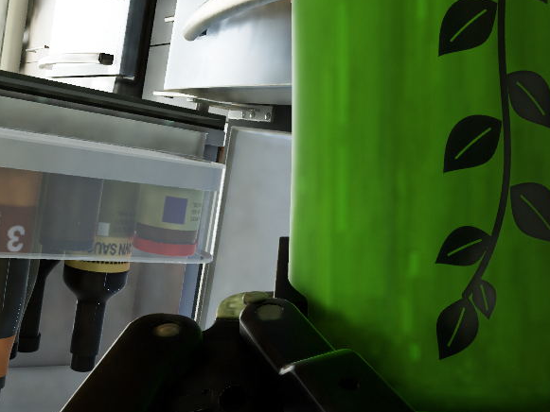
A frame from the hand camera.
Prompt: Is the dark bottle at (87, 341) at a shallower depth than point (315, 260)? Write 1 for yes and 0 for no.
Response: 0

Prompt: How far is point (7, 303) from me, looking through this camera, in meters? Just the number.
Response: 0.548

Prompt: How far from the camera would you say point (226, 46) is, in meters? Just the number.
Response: 0.599

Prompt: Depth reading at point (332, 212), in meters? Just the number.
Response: 0.121

